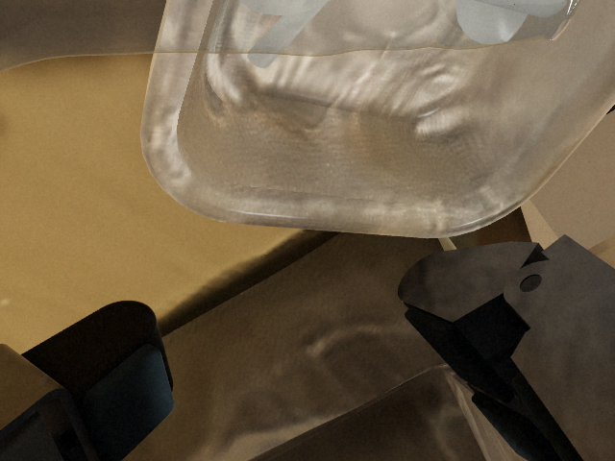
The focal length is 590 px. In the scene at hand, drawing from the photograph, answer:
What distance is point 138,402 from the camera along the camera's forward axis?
4.76 inches

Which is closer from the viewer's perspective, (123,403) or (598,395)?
(598,395)

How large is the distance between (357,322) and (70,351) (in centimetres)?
15.1

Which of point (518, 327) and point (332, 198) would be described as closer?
point (518, 327)

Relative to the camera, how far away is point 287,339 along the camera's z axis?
0.868 ft

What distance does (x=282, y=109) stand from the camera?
0.201m

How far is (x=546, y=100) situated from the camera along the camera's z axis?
202 millimetres

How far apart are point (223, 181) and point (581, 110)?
121 millimetres

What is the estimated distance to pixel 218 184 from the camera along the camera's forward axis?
17.9 centimetres

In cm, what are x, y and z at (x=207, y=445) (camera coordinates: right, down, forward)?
(-4.4, 9.4, 25.8)

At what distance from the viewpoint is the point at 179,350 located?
29.2 centimetres

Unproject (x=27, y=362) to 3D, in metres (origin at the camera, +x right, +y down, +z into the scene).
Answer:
(-0.053, 0.025, 0.111)

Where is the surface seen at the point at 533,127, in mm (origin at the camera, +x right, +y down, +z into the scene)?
(80, -36, 207)

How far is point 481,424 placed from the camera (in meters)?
0.241

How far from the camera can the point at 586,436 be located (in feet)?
0.233

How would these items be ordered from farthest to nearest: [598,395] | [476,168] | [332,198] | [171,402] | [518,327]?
[476,168], [332,198], [171,402], [518,327], [598,395]

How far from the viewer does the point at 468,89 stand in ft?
0.728

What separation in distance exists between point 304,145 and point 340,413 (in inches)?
4.31

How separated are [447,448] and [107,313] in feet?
0.487

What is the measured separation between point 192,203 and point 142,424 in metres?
0.068

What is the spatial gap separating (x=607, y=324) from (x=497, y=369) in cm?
3.3

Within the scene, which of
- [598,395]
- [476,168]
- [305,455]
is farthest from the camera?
[305,455]

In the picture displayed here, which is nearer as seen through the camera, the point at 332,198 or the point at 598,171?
the point at 332,198
